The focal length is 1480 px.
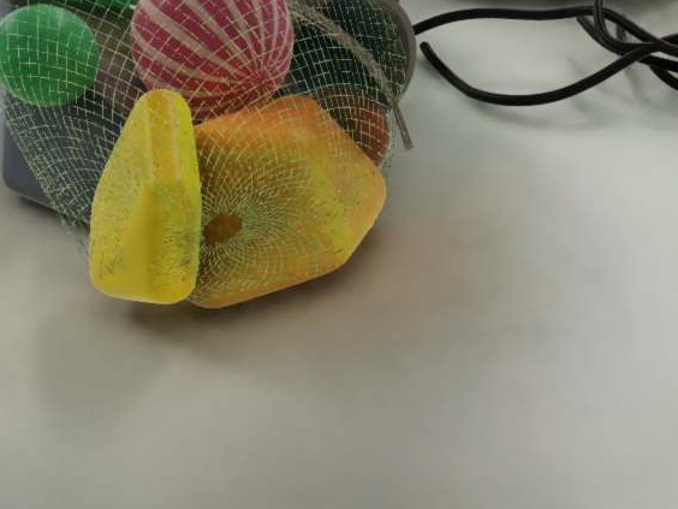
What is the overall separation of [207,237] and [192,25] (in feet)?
0.208

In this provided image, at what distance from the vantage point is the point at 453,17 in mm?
555

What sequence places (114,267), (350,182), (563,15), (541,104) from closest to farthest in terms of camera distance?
1. (114,267)
2. (350,182)
3. (541,104)
4. (563,15)

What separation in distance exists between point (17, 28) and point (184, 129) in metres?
0.065

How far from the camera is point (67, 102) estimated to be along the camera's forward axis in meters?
0.433

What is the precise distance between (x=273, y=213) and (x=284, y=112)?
1.66 inches

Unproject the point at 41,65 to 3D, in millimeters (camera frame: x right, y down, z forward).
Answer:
(-83, -53, 418)

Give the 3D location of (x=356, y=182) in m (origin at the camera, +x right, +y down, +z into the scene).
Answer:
(0.005, -0.020, 0.412)

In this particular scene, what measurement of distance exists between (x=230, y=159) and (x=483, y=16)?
0.649 feet

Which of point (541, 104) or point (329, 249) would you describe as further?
point (541, 104)

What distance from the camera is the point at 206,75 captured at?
16.32 inches

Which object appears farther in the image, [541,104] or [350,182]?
[541,104]

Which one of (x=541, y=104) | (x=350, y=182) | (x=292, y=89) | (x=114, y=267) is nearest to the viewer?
(x=114, y=267)

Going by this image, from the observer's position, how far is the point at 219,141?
1.276 feet

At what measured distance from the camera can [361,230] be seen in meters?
0.417

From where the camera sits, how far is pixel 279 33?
0.402 meters

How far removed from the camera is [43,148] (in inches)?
17.72

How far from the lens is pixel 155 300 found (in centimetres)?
37.6

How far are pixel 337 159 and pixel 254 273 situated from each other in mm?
39

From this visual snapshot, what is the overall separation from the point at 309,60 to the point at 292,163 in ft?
0.529

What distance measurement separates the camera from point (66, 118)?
44.5 cm

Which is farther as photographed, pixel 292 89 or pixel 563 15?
pixel 563 15

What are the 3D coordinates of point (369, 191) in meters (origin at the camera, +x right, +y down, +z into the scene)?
(0.009, -0.018, 0.422)
